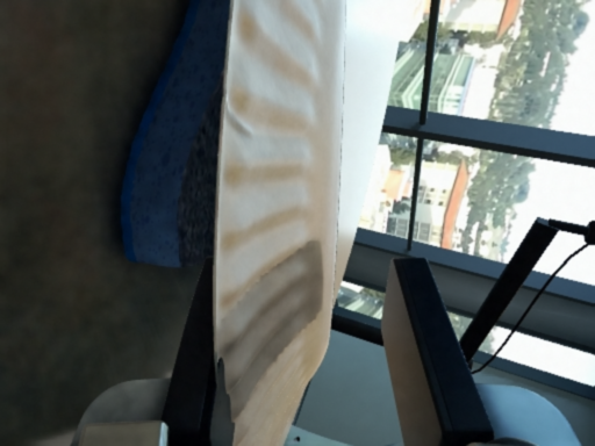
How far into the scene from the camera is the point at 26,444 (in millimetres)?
130

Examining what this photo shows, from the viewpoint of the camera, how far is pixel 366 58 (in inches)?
14.84

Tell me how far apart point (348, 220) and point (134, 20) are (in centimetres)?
34.7

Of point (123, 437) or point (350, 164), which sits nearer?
point (123, 437)

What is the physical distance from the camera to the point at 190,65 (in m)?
0.143

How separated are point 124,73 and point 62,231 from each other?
0.051 meters

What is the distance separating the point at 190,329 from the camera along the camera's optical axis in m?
0.068

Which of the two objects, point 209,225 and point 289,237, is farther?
point 209,225

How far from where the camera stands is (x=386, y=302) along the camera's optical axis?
9.1cm

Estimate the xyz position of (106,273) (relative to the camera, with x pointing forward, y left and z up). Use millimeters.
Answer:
(145, 64, -17)

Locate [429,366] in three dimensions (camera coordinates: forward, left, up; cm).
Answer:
(6.3, -1.9, -2.1)

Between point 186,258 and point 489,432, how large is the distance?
0.111 metres

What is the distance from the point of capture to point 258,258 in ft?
0.223

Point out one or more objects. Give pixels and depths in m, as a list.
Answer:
- white paper plate [263, 96]: 0.059 m

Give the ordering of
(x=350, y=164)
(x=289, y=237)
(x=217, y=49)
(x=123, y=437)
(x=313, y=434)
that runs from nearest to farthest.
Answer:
(x=123, y=437)
(x=289, y=237)
(x=217, y=49)
(x=350, y=164)
(x=313, y=434)

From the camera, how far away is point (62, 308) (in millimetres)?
131

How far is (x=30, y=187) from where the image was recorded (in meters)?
0.112
